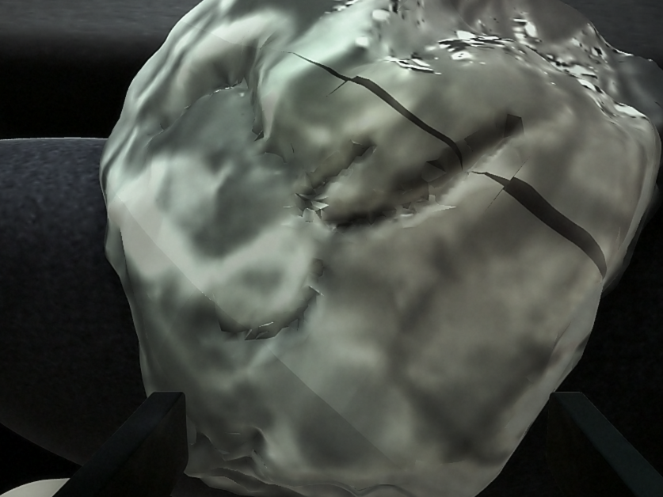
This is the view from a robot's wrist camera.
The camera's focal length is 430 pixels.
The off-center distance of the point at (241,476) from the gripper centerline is 4.8 cm to the left.
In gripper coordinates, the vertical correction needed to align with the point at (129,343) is 1.6 cm down.
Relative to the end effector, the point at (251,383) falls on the left.
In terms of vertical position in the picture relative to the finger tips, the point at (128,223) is further up.
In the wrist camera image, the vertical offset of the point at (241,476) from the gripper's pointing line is 5.3 cm down.
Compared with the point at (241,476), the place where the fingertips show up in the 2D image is higher.
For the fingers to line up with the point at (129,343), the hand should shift 10.4 cm to the left.
